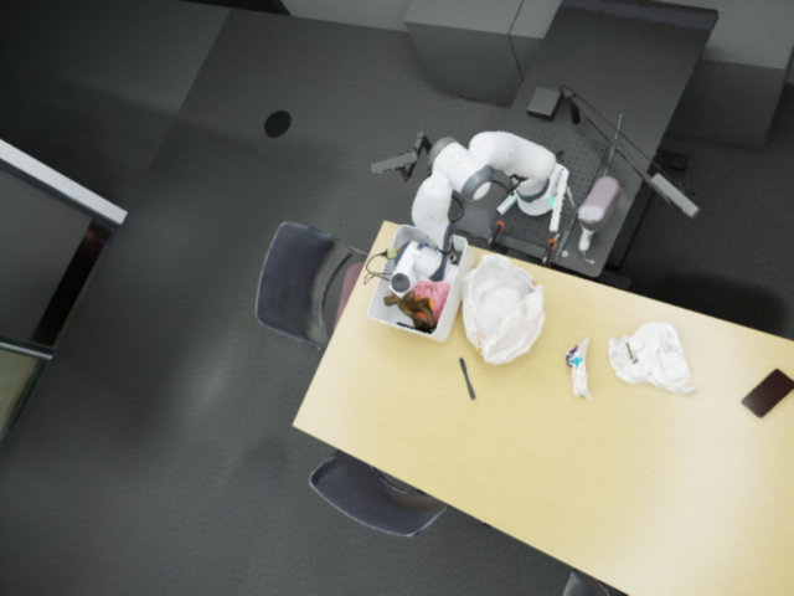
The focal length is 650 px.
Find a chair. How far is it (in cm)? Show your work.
Position in the image: (397, 513)
Opposite edges: (315, 468), (427, 525)
Apparent size = sqrt((427 - 315)^2 + (525 - 468)^2) = 126 px
Real size: about 46.9 cm
Depth = focal length * real size / apparent size = 650 * 46.9 / 126 = 241.9 cm
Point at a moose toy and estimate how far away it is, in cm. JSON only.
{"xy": [410, 298], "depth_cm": 248.6}
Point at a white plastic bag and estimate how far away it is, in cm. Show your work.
Position in the image: (490, 313)
Opposite edges: (504, 257), (504, 363)
Apparent size = 363 - 257 = 106 px
Real size: about 37.5 cm
Depth = focal length * real size / apparent size = 650 * 37.5 / 106 = 230.0 cm
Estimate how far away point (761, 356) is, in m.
2.030
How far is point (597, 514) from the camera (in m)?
2.066
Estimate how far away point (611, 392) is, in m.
2.160
